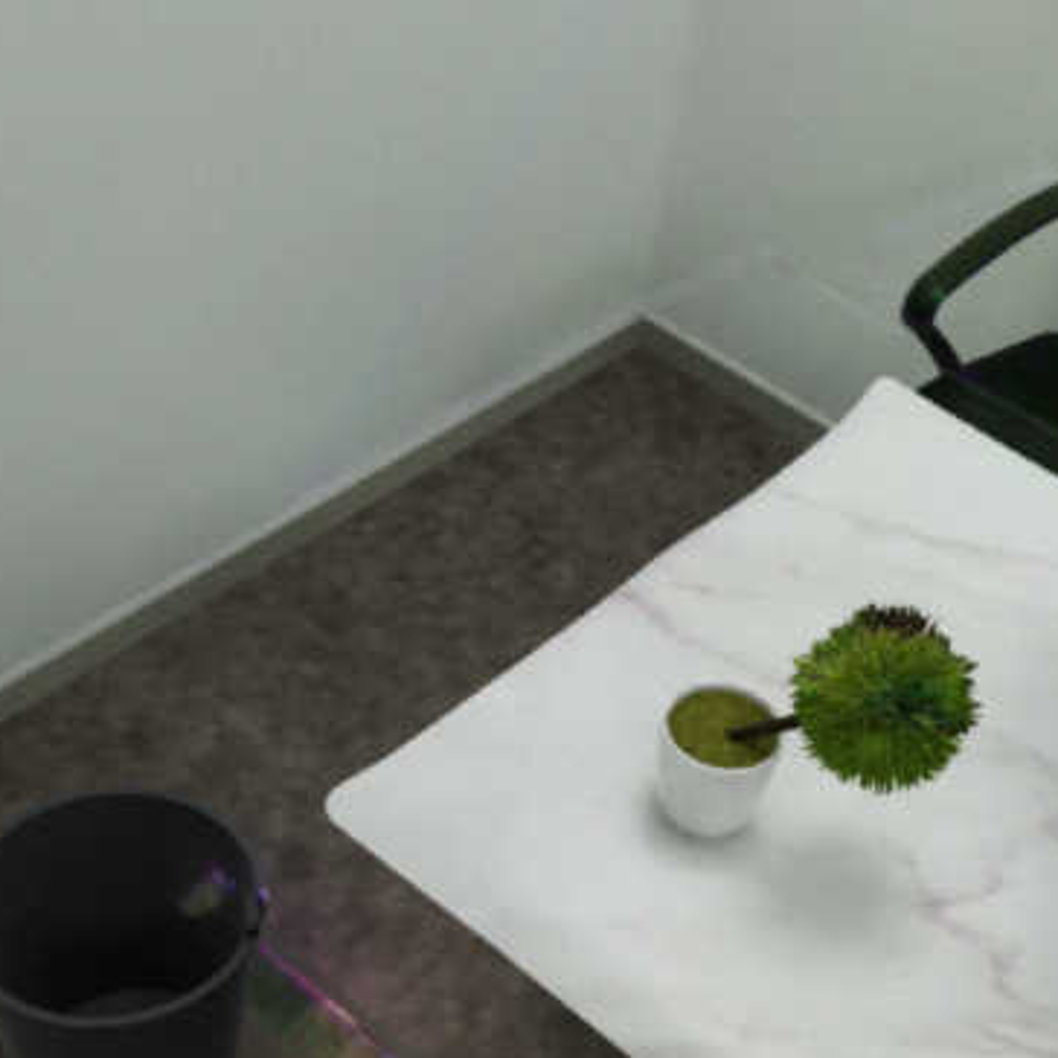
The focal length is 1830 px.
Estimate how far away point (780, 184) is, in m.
2.45
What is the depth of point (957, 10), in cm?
215.7
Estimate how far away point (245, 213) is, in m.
1.94
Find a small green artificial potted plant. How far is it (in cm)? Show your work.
Pixel: (899, 725)
Endpoints: (657, 750), (973, 678)
Size in the image = √((973 - 657)² + (750 - 678)²) = 324 px
Physical size ≈ 19.5 cm
Depth = focal length · physical size / size in the image = 1830 · 19.5 / 324 = 110.1 cm
